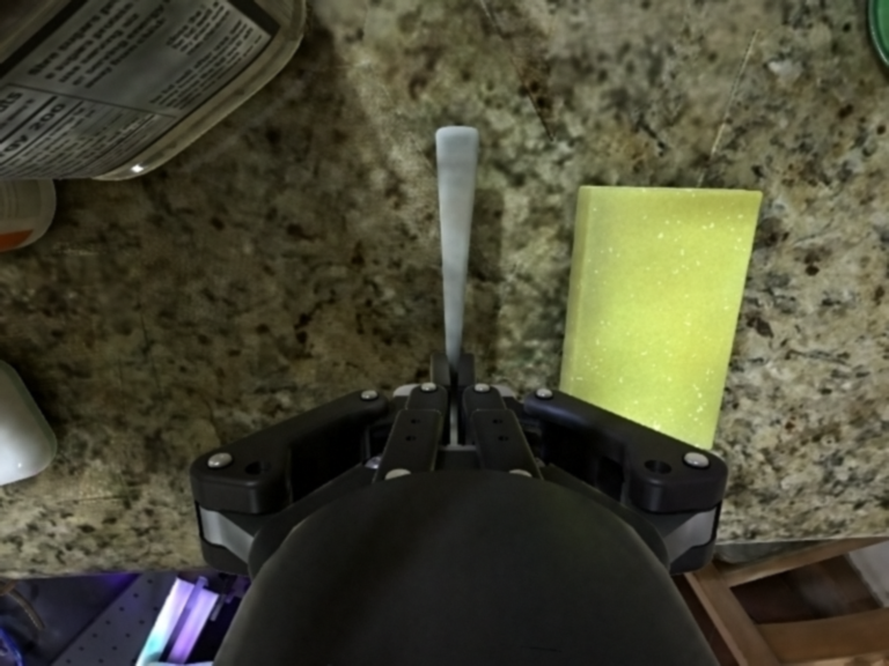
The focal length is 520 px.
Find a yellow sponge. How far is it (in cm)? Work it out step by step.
Pixel: (665, 265)
Edges: (569, 288), (737, 321)
Span in pixels = sqrt((737 - 569)^2 + (321 - 288)^2) = 171 px
Actual span: about 7.1 cm
Depth = focal length * actual span / span in pixels = 520 * 7.1 / 171 = 21.6 cm
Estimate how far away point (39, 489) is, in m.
0.26
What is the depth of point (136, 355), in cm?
24.2
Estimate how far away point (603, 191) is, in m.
0.20
